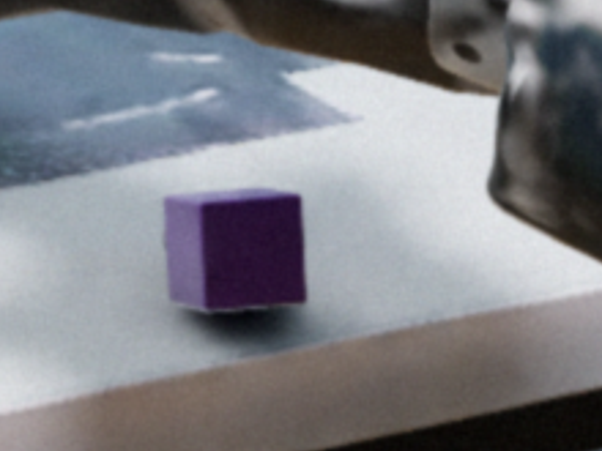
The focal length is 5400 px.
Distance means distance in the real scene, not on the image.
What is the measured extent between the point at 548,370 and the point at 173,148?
8.3 centimetres

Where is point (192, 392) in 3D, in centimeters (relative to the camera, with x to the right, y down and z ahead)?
(-1.6, 2.5, 81.5)

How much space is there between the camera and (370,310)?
0.840 meters

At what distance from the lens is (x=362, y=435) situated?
2.746 feet

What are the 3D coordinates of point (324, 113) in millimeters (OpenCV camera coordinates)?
(4, -19, 920)

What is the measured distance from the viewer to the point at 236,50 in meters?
0.947

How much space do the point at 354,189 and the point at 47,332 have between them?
0.083 m

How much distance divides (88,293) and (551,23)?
0.357m

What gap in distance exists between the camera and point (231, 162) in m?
0.896

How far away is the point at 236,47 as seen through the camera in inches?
37.32

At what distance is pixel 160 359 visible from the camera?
81.6 cm

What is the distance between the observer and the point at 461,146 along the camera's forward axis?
2.986ft

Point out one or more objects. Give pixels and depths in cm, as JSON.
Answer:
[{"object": "purple cube-headed peg", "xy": [217, 258], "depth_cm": 82.0}]

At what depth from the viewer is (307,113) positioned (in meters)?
0.919
